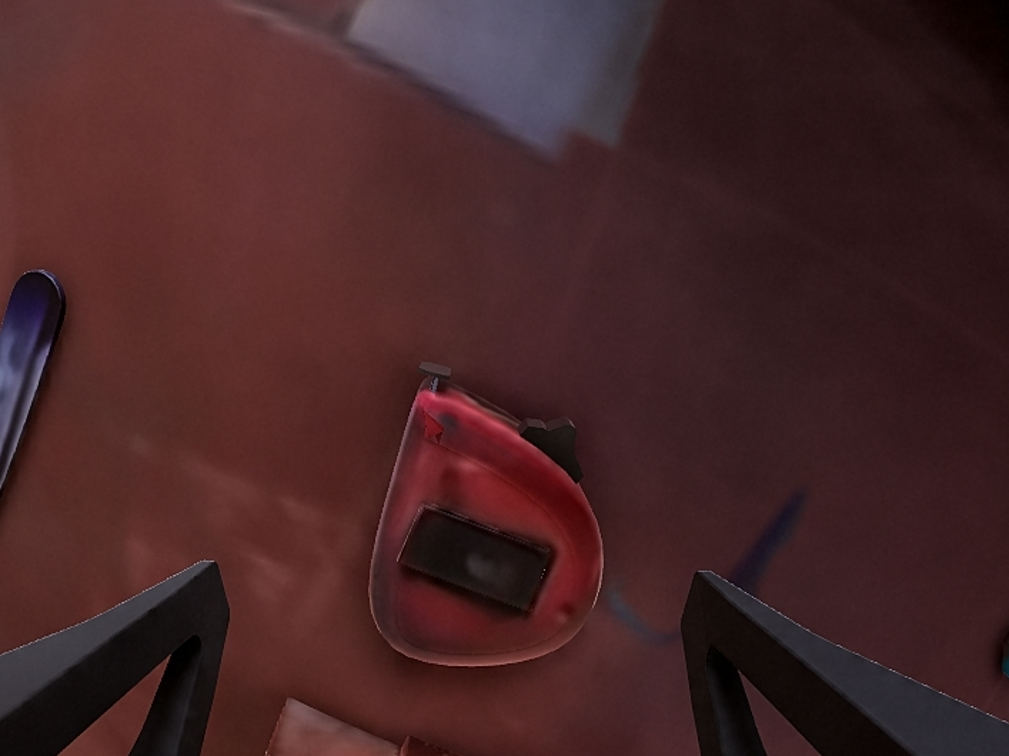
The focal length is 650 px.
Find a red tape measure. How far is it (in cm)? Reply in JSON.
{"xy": [461, 529], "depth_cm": 14.2}
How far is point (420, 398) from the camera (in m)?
0.144
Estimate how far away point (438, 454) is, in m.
0.140
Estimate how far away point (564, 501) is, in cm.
14.5
